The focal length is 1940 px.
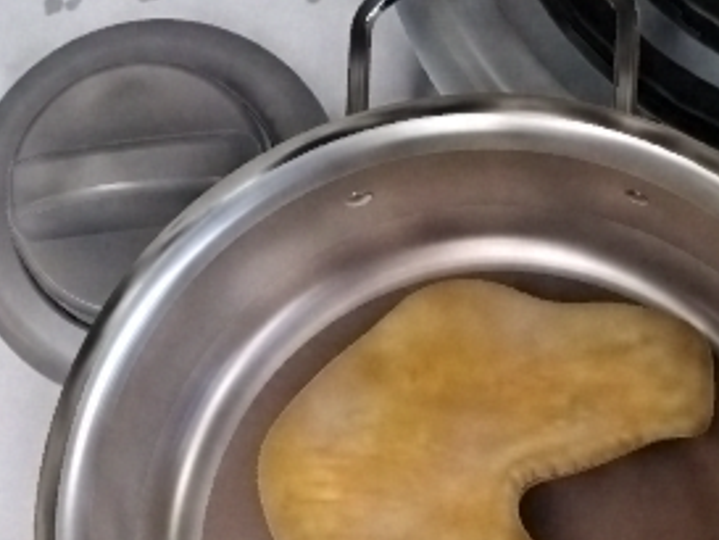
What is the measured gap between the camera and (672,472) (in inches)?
9.55

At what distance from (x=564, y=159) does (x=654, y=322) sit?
0.02 m

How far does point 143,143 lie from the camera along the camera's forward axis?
0.805ft

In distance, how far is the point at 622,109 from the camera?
0.761 feet

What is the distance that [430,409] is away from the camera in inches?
9.23

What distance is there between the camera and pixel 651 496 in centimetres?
24.2

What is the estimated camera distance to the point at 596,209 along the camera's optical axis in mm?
245

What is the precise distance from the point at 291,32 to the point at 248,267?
0.138ft

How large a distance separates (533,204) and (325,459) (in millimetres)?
43

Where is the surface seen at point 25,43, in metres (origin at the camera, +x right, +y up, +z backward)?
(-0.048, 0.032, -0.272)

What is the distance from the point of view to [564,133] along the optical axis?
229mm

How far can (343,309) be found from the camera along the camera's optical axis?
0.840ft

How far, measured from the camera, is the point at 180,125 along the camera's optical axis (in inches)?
10.06

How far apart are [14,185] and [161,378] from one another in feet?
0.11

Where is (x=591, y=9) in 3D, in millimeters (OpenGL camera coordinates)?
(29, 33, -246)

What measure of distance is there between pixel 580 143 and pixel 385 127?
0.075 feet

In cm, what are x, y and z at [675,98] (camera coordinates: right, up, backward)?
(3.9, 2.1, -24.3)
